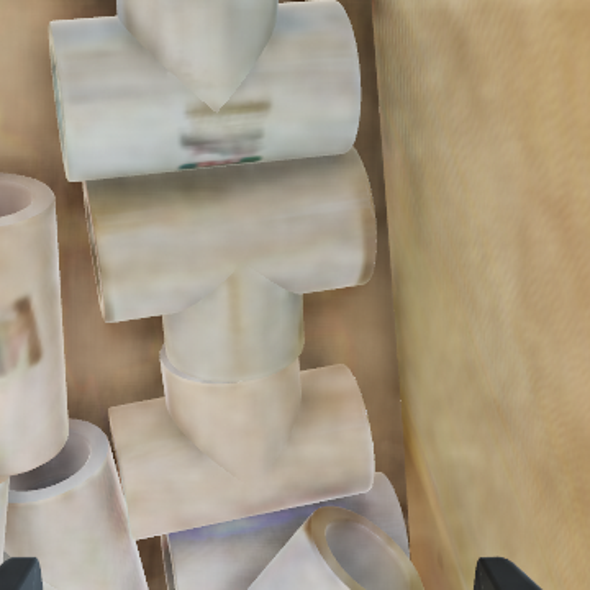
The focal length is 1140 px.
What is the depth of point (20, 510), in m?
0.264
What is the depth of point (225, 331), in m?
0.254
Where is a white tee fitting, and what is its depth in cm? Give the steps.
Pixel: (210, 92)
Edge pixels: (54, 95), (358, 63)
Span in pixels = sqrt((358 - 54)**2 + (95 - 63)**2) = 306 px
True span ~ 6.2 cm
Distance = focal length * true span / span in pixels = 1140 * 6.2 / 306 = 23.1 cm
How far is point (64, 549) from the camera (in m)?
0.270
